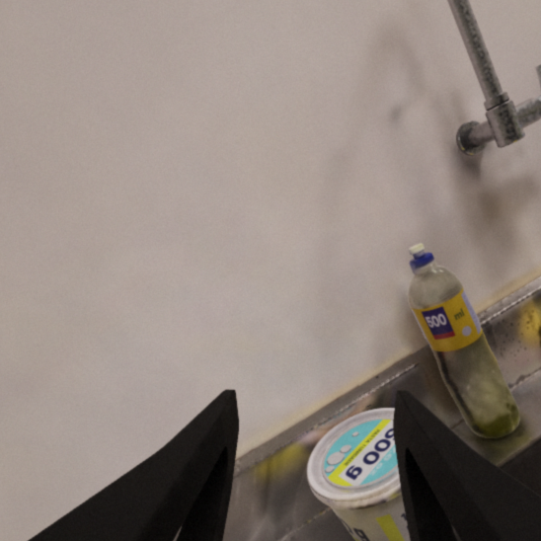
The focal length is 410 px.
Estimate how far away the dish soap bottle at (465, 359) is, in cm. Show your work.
True size ≈ 19.1 cm
Edges: (426, 272), (500, 437)
Size in pixels = sqrt((500 - 426)^2 + (437 - 272)^2) = 181 px
Depth = focal length * true size / size in pixels = 410 * 19.1 / 181 = 43.3 cm
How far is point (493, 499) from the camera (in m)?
0.06
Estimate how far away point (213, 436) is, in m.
0.09
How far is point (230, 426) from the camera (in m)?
0.10
